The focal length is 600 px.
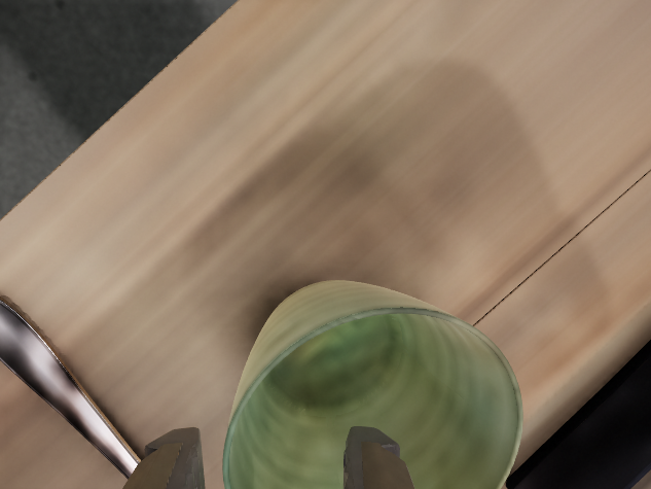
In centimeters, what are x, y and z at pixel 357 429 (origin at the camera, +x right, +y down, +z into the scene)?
(0.8, 4.5, 14.8)

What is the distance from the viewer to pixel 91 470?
0.219 m

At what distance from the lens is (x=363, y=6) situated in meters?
0.189

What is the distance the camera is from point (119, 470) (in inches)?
8.48

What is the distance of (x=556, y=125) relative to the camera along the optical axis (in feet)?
0.711

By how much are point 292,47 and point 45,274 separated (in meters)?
0.106

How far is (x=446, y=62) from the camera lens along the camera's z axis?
0.658 feet

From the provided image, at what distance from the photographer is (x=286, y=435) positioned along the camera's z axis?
0.208 metres

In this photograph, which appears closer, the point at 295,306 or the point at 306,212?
the point at 295,306

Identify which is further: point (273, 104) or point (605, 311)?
point (605, 311)

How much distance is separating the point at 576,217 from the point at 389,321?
0.083 m

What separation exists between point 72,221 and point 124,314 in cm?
3.5

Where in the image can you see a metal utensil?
[28,349]

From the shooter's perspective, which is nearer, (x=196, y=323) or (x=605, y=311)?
(x=196, y=323)

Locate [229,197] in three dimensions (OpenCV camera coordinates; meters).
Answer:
(-0.031, -0.016, 0.199)

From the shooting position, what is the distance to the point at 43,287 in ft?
0.638

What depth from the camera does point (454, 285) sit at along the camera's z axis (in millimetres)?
228

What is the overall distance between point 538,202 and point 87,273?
0.527ft
